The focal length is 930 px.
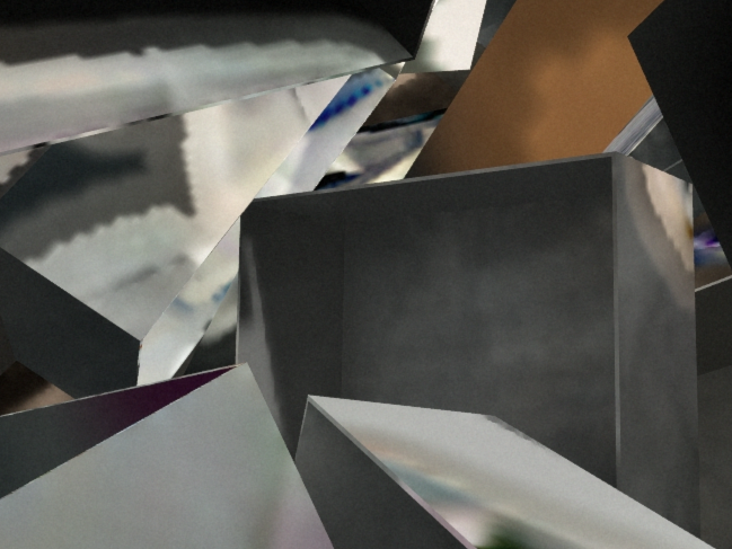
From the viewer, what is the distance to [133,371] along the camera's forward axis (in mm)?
267

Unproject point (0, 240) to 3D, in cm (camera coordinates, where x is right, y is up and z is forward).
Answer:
(-9.1, 0.9, 23.7)

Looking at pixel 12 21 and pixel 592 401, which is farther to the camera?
pixel 592 401

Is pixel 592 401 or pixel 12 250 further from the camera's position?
pixel 592 401

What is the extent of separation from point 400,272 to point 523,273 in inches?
1.87

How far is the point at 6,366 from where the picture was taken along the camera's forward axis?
18.73 inches

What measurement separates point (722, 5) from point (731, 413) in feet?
0.624

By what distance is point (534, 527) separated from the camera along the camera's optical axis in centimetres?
15.3

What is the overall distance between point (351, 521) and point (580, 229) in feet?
0.361

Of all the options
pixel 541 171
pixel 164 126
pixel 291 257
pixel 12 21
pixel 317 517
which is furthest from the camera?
pixel 291 257

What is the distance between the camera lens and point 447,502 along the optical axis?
15.7cm

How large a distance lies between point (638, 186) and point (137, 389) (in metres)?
0.127

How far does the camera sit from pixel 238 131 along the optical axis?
26.4cm

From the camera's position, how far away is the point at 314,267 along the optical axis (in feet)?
1.047

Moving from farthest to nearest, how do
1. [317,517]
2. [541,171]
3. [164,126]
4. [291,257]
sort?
[291,257] > [164,126] > [541,171] > [317,517]

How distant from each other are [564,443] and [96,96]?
0.529 ft

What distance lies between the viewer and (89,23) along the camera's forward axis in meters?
0.216

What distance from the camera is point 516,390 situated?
0.283 meters

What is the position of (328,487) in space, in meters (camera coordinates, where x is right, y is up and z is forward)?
(-0.009, -0.050, 0.221)

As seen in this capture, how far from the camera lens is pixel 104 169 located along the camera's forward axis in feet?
0.821

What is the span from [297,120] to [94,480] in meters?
0.159

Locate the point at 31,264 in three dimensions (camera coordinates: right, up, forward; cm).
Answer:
(-8.3, 0.3, 23.7)

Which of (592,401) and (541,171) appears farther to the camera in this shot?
(592,401)
